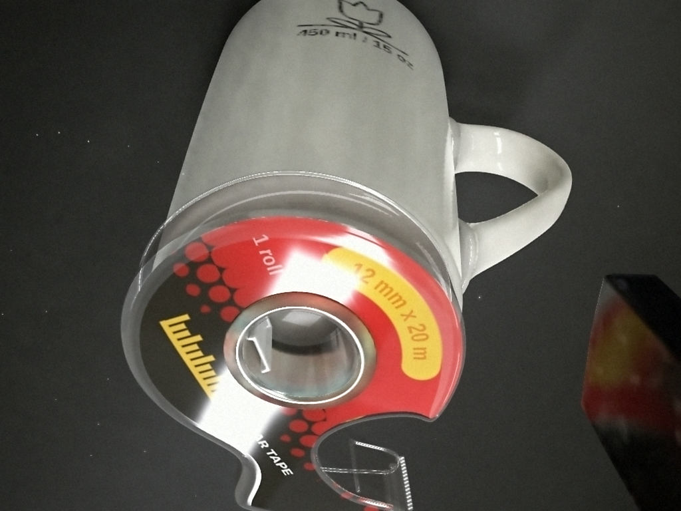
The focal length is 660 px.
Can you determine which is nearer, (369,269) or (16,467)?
(369,269)

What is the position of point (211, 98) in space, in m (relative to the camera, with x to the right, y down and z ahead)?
(-0.035, -0.043, 0.182)

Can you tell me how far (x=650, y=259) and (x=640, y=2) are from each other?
112 millimetres

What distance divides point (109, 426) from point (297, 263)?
0.935ft

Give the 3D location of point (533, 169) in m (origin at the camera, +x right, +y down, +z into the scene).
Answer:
(0.066, -0.029, 0.226)

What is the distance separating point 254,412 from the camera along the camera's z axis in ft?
0.47

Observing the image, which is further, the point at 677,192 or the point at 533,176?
the point at 677,192

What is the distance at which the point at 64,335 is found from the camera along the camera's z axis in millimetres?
324

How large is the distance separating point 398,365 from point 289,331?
0.03 meters

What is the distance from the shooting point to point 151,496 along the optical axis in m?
0.40

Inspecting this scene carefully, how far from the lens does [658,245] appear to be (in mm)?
286

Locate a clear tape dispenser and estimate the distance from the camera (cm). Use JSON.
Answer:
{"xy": [199, 351], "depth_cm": 13.2}

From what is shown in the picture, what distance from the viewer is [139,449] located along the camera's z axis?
14.64 inches

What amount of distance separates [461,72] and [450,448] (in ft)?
0.69

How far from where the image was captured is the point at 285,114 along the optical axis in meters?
0.15

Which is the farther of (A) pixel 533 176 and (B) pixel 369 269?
(A) pixel 533 176

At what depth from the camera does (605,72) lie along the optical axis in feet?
0.80

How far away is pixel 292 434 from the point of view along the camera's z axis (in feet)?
0.48
